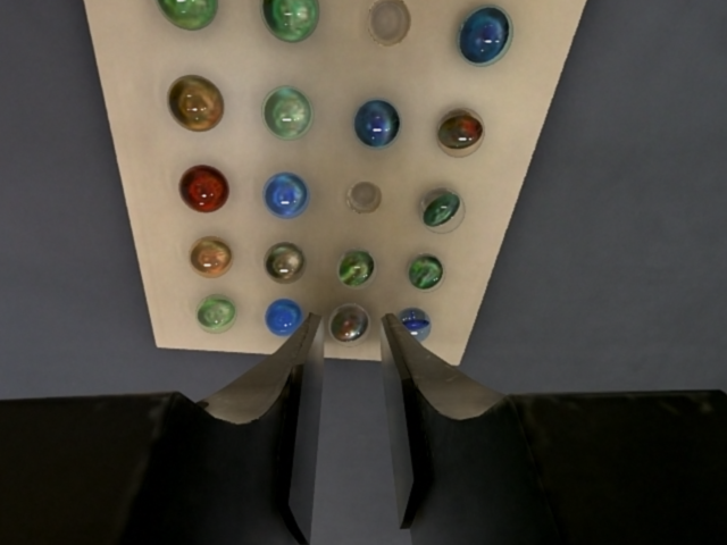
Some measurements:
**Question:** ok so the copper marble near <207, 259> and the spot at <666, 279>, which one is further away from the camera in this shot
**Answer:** The spot at <666, 279>.

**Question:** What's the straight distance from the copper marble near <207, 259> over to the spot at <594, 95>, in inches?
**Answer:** 5.1 inches.

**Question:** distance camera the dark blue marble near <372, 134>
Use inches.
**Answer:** 4.2 inches.

